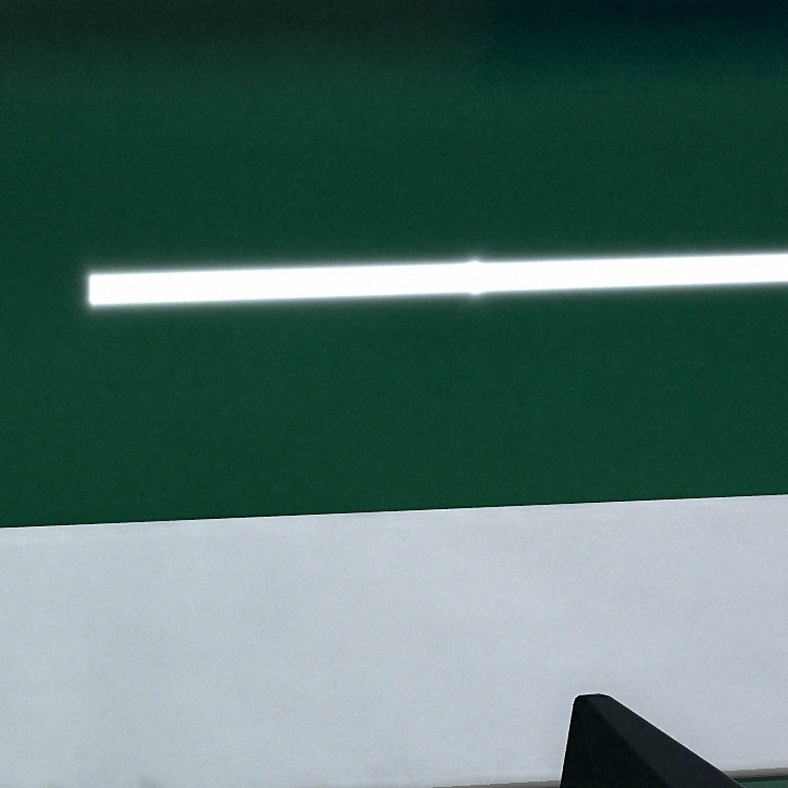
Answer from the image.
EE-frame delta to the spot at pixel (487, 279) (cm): right: 5.0; up: 0.6; forward: 10.6
